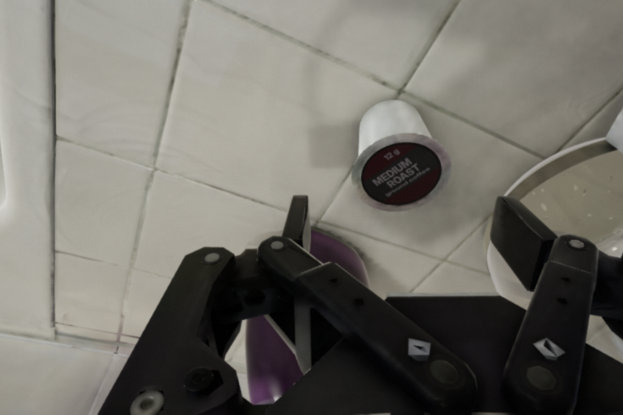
According to the camera on the gripper, do we move up or down to point at the white coffee pod?

Up.

to get to the surface at <63, 0>, which way does the gripper go and how far on each axis

6.0 inches left / 3.4 inches up / 1.7 inches forward.

The gripper tips — how far from the surface at <65, 56>?

Approx. 7.1 inches.

If you want to line up with the surface at <104, 159>, is it a left or a right move?

Left.

Please report the left/right offset of the white coffee pod from the gripper.

0.1 inches left.

What's the z-distance of the white coffee pod from the camera?

Approx. 7.1 inches.

